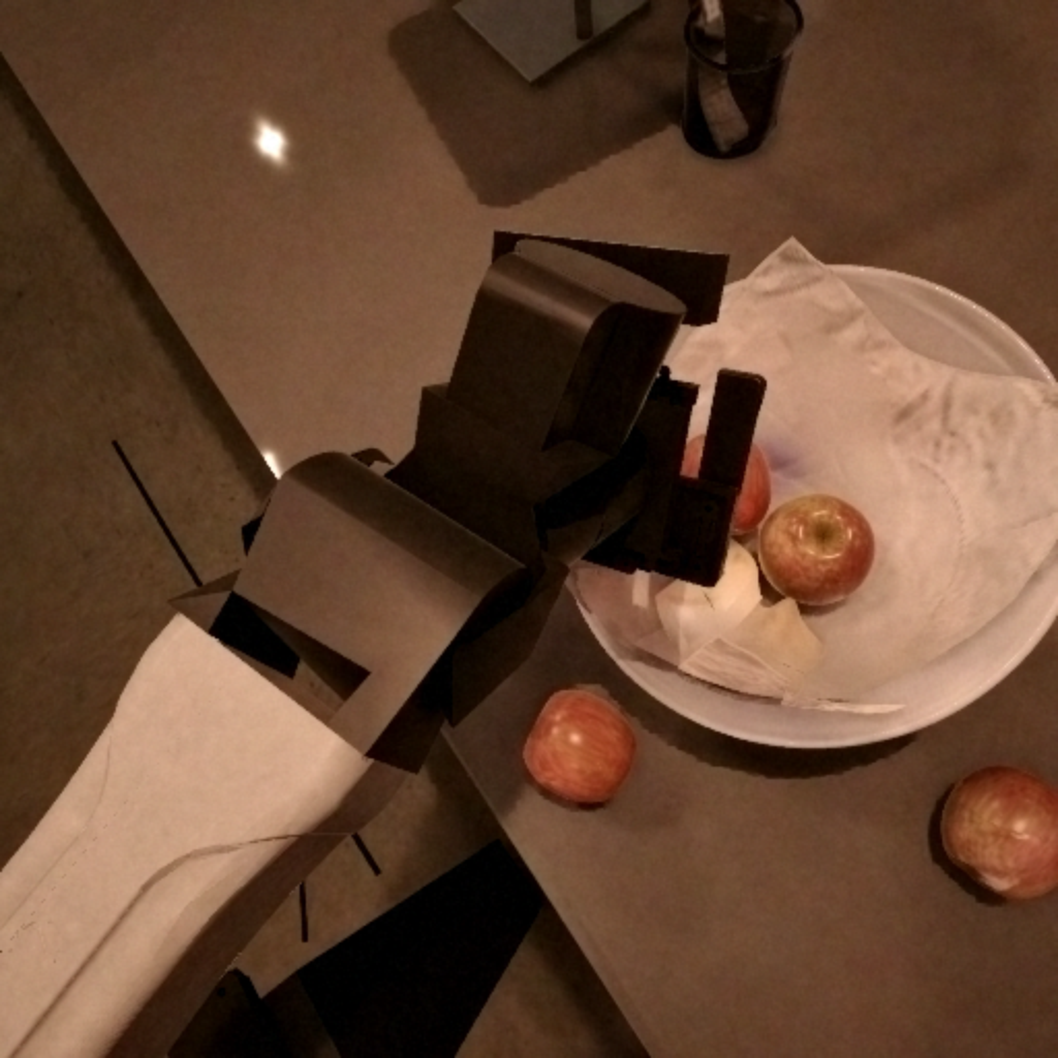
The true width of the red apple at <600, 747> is 73 millimeters.
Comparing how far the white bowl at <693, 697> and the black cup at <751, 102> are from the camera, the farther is the black cup.
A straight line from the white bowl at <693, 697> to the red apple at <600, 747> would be 72 millimeters long.
